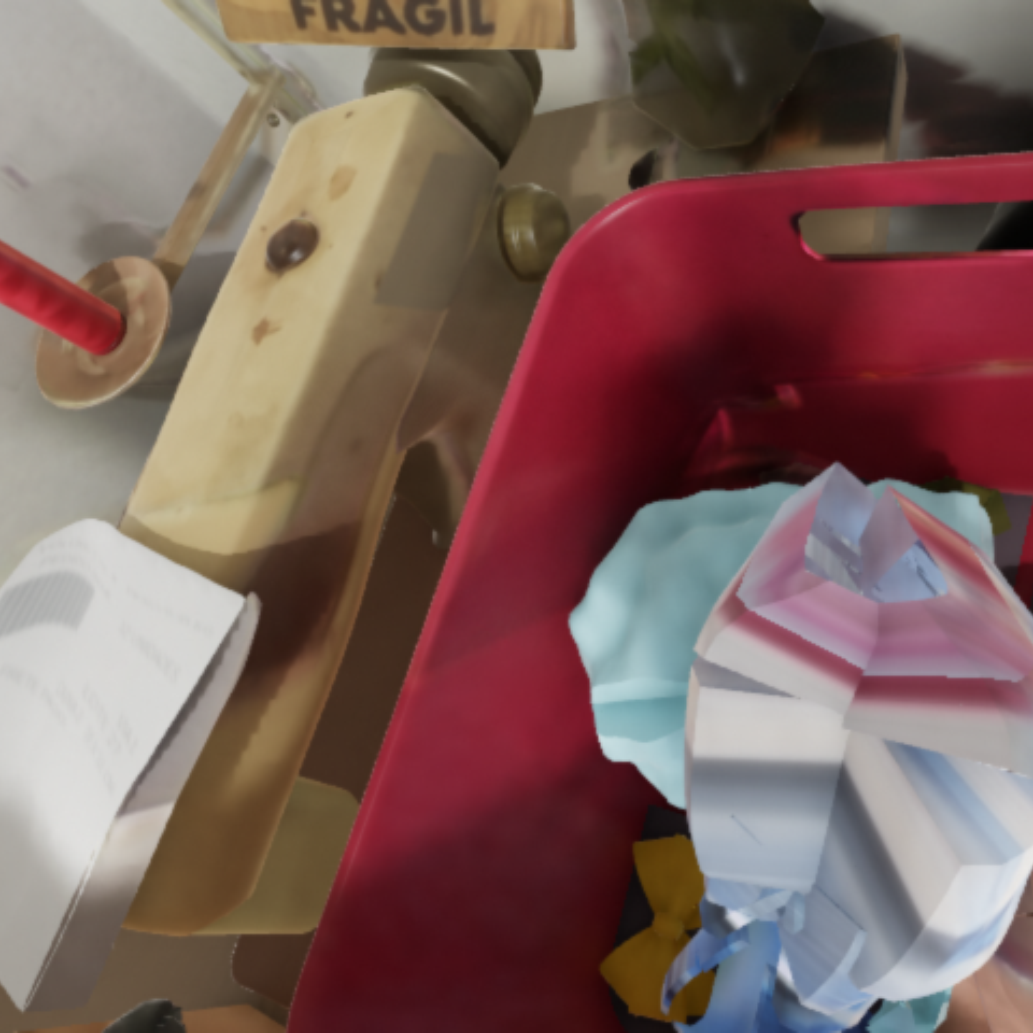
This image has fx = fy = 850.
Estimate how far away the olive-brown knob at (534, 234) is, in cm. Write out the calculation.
Physical size ≈ 4.9 cm
Endpoints: (534, 185), (534, 283)
Size in the image = 283 - 185 = 98 px
Distance from the camera = focal length * physical size / size in the image = 850 * 4.9 / 98 = 42.5 cm
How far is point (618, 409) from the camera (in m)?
0.38
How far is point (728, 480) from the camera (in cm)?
45.6
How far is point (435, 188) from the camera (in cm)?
40.2
